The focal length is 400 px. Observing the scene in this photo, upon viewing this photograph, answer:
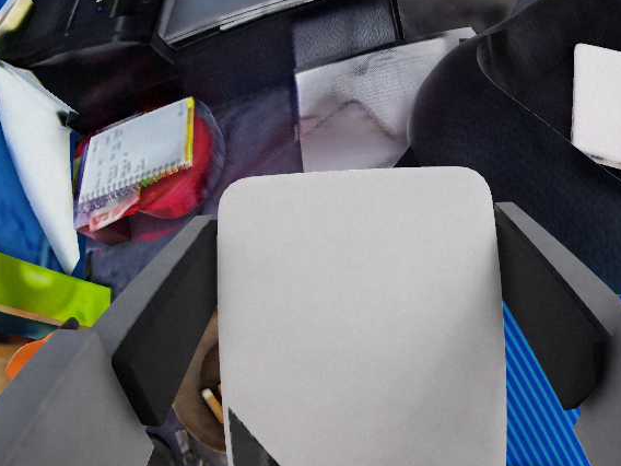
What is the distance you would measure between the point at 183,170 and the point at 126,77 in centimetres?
11.8

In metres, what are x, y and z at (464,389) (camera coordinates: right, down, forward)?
(0.027, 0.028, 0.063)

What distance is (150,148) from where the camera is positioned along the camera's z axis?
0.366 meters

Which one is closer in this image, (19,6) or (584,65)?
(584,65)

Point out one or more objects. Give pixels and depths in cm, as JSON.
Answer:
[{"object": "black printer", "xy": [107, 26], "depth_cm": 32.3}, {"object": "white rectangular block", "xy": [602, 81], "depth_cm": 26.4}, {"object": "white sheet", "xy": [44, 175], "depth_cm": 36.4}]

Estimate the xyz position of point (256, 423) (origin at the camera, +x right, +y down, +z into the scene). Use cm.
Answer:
(-1.0, 3.4, 6.7)

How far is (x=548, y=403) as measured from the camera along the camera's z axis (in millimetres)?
214

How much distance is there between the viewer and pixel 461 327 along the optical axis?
0.066 meters

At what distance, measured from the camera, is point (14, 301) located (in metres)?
0.294

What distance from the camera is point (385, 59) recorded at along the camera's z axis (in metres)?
0.363

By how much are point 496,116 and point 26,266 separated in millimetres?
407

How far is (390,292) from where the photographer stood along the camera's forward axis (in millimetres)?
69

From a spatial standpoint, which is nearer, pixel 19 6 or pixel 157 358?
pixel 157 358

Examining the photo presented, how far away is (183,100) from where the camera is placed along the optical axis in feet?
1.256

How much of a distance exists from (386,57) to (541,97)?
0.153 m

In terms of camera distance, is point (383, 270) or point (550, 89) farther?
point (550, 89)

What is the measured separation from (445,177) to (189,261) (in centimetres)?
4.8

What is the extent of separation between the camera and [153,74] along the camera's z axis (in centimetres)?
35.9
